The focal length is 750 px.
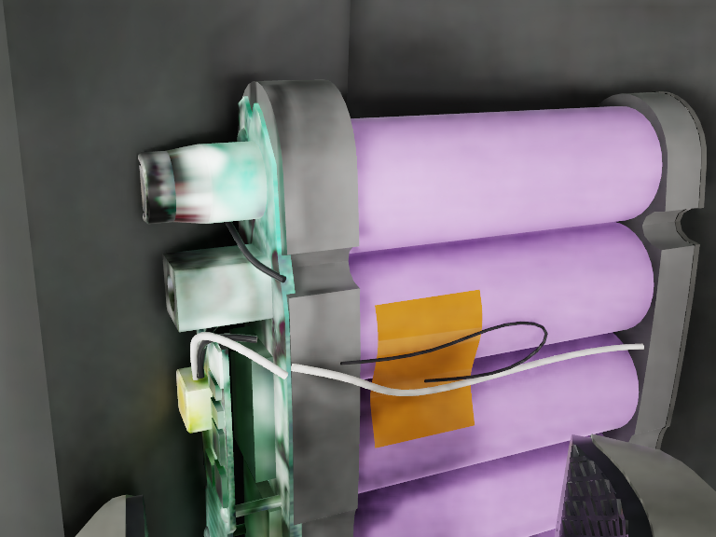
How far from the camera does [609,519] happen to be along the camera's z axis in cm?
8.4

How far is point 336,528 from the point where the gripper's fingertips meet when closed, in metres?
0.007

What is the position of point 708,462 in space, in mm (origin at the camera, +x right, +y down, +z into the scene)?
(79, 44, 170)

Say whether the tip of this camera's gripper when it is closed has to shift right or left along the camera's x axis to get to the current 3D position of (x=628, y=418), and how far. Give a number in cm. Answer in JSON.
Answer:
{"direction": "right", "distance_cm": 5.4}

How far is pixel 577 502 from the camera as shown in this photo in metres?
0.09

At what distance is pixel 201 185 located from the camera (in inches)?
4.16

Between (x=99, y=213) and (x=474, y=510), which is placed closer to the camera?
(x=99, y=213)

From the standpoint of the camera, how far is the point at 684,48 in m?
0.14

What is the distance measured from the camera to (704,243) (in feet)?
0.51

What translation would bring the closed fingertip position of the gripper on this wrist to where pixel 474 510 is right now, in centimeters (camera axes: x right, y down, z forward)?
(2.3, 0.6, 1.8)

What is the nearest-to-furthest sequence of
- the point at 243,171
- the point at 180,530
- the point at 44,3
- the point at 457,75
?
the point at 44,3
the point at 243,171
the point at 180,530
the point at 457,75

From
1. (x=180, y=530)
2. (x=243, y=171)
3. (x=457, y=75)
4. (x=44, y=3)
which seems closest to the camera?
(x=44, y=3)

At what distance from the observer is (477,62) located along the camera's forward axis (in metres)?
0.16

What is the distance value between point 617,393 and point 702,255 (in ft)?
0.12

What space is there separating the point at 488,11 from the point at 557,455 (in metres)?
0.09

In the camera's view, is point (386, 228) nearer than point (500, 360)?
Yes

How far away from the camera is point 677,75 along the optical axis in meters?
0.15

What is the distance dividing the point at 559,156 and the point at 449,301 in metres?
0.03

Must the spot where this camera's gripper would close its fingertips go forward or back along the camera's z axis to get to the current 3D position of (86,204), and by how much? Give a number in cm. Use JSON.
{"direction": "back", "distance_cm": 2.3}

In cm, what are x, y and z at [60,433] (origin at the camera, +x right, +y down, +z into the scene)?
(-4.0, 2.2, 10.1)

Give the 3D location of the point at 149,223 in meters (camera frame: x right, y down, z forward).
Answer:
(-0.030, -0.007, 0.108)

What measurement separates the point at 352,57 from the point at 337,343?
0.274 feet

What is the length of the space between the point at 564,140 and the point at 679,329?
4.6 cm

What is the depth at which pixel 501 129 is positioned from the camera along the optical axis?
0.12m

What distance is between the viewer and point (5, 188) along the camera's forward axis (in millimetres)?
89

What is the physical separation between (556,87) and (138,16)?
9.0 cm

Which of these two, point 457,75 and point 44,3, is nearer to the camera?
point 44,3
